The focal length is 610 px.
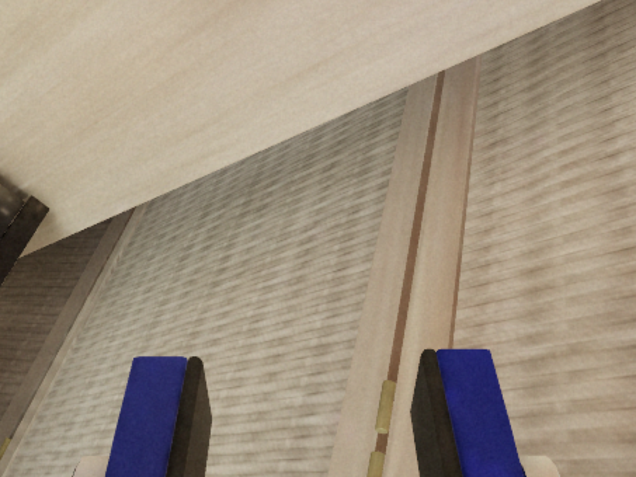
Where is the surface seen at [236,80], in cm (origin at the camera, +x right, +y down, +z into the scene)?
(-4.4, -8.6, 33.0)

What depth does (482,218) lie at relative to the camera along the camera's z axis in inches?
11.63

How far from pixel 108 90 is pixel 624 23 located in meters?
0.28

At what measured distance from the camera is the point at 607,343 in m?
0.22

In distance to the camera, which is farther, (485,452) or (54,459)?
(54,459)

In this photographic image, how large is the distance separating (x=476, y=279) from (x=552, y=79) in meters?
0.12

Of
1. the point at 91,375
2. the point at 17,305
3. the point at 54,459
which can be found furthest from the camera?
the point at 17,305

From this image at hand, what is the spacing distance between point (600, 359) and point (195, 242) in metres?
0.35

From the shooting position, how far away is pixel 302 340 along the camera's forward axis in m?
0.33

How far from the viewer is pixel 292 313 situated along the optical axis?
13.95 inches

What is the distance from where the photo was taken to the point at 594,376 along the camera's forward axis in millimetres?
214

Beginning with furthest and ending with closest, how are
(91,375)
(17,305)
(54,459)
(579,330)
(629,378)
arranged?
(17,305), (91,375), (54,459), (579,330), (629,378)

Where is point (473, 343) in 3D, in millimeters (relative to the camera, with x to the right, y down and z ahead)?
(64, 43, 256)

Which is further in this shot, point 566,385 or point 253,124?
point 253,124

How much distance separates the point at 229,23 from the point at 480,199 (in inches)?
5.99

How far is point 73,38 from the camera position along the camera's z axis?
13.01 inches

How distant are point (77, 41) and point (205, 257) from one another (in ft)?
0.64

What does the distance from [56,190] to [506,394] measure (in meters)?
0.36

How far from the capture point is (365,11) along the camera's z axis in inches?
11.06

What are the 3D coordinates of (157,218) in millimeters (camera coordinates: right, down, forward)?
(-158, -20, 602)

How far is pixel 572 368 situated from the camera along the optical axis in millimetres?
221

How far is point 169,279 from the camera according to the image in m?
0.50
